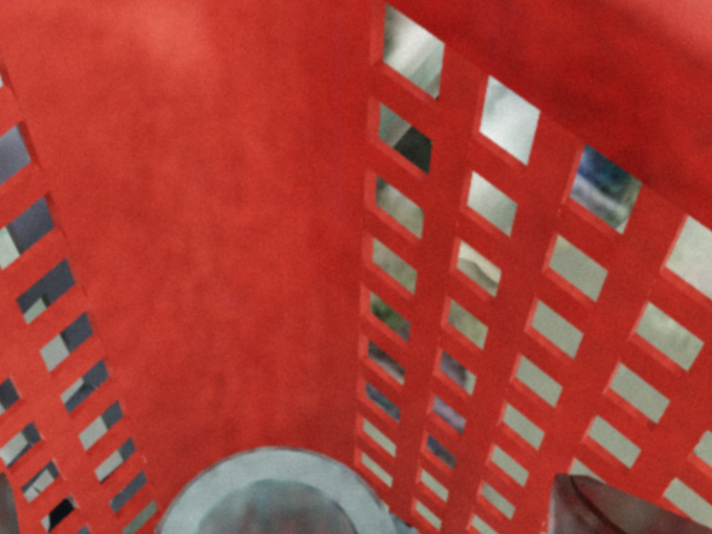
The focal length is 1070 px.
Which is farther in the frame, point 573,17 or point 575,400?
point 575,400

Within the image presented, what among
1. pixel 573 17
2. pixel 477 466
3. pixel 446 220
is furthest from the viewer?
pixel 477 466

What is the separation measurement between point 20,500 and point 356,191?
5.1 cm

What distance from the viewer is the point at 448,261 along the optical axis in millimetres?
92

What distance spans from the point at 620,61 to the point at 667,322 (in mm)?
864

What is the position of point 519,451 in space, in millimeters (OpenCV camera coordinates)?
(16, 18, 104)

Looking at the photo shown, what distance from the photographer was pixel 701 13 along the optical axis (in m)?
0.061

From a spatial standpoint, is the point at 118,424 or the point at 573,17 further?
the point at 118,424

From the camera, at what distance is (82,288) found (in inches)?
4.02

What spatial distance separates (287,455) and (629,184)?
0.789m

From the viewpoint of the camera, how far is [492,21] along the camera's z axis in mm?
71

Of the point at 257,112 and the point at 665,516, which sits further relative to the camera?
the point at 257,112

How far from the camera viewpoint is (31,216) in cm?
16.9

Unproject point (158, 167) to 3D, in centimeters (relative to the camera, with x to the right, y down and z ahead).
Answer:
(-1.8, -0.9, 9.9)

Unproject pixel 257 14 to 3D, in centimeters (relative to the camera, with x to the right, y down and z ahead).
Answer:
(-0.8, -2.0, 8.7)

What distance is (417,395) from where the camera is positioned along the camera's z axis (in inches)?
4.43

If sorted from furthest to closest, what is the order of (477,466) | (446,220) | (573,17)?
(477,466) > (446,220) > (573,17)

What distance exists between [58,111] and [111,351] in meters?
0.033

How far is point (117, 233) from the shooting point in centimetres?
10.1

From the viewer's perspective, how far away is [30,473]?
4.44 inches

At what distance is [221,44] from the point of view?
9.0 cm

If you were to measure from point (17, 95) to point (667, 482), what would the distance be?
2.41 inches

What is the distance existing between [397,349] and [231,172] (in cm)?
2.5
